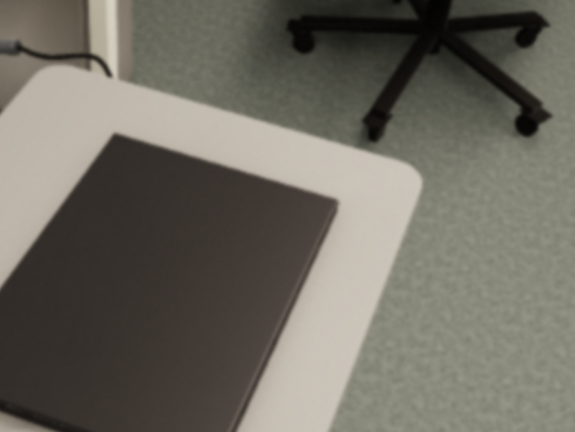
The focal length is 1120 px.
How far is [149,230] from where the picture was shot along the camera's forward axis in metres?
0.987

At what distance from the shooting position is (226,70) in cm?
253.6

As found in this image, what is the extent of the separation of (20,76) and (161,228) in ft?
4.575

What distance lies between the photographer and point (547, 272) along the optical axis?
216.7 cm

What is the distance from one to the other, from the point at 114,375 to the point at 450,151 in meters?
1.628

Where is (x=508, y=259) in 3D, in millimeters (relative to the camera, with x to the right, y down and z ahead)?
(431, 85, 2184)

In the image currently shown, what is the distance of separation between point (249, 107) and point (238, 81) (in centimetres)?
9.1

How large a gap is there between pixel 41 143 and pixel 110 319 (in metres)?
0.252

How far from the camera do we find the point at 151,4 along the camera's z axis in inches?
106.15

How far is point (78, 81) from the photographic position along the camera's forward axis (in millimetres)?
1158

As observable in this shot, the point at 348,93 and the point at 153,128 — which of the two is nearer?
the point at 153,128

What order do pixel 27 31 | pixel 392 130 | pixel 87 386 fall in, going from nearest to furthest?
pixel 87 386
pixel 27 31
pixel 392 130

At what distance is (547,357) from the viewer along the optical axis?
2.015 metres

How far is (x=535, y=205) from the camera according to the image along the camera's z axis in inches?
90.67

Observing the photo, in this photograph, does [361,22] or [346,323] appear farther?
[361,22]

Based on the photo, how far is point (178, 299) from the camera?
0.932 m

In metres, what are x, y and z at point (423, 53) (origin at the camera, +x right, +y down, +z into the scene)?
(0.298, -0.357, 2.444)
